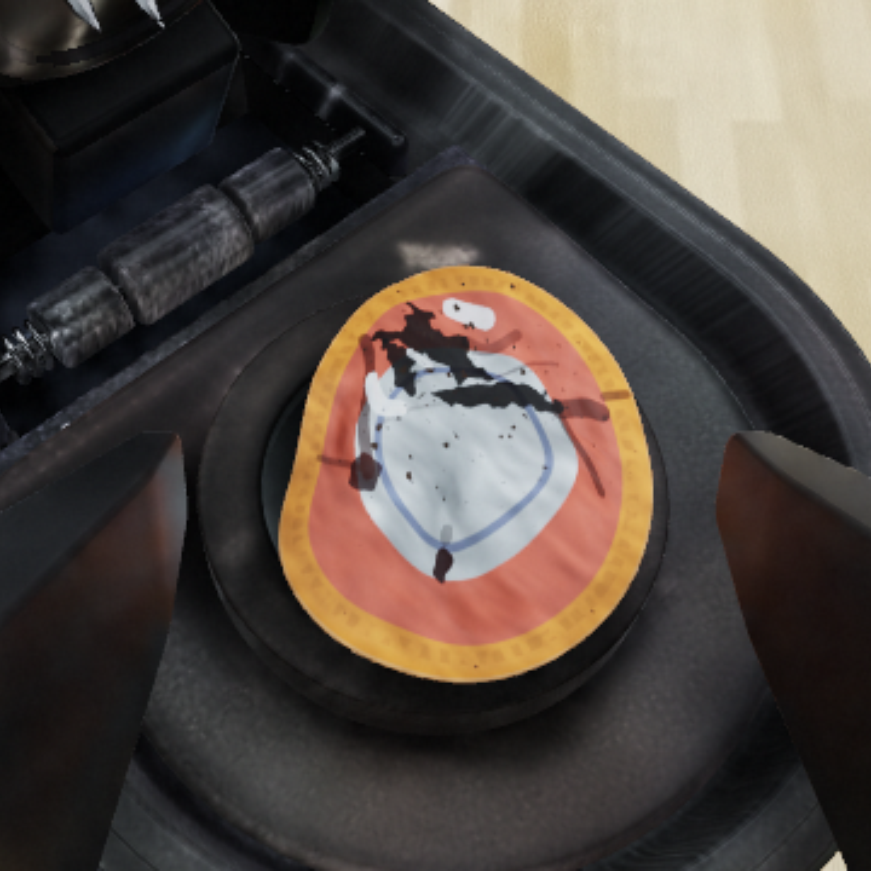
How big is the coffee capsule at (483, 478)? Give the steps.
Real size ≈ 4.2 cm
Edges: (300, 437), (650, 516)
Size in pixels = √((650 − 300)² + (516 − 437)²) = 359 px
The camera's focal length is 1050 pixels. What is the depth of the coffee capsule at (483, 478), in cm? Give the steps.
Distance from the camera = focal length × real size / size in pixels = 1050 × 4.2 / 359 = 12.3 cm
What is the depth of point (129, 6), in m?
0.119
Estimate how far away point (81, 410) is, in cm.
14.4
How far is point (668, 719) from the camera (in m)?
0.127
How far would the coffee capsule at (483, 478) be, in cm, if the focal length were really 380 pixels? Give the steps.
Distance from the camera = focal length × real size / size in pixels = 380 × 4.2 / 359 = 4.4 cm
